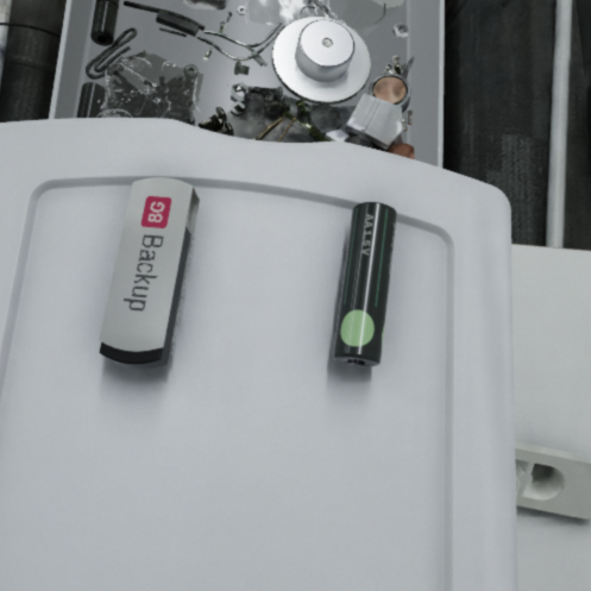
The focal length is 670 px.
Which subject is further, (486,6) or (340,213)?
(486,6)

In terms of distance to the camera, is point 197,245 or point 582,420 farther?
point 582,420

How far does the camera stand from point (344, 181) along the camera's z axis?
0.22 metres

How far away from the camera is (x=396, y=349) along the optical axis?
21.3cm

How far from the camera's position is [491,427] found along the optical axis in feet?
0.69

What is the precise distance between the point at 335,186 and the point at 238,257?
4.1 cm

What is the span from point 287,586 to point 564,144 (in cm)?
131.4

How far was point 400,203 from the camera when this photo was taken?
223 millimetres

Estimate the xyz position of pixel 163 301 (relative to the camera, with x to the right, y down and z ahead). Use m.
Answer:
(-0.037, 0.002, 0.187)

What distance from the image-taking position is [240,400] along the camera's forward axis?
0.20 m

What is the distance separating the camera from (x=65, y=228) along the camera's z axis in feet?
0.68

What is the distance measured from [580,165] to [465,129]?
0.818ft

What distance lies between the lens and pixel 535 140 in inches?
53.68

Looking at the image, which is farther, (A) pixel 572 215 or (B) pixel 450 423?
(A) pixel 572 215

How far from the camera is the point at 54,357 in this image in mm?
198

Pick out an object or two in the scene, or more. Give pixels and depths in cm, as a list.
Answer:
- flanged metal cylinder (343,64): 28.5 cm
- battery (368,271): 19.9 cm
- usb stick (155,301): 18.8 cm
- clear plastic bag (373,1): 31.4 cm

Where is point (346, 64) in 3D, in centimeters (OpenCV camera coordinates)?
(2.2, -10.1, 28.8)

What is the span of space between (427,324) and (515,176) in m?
1.21
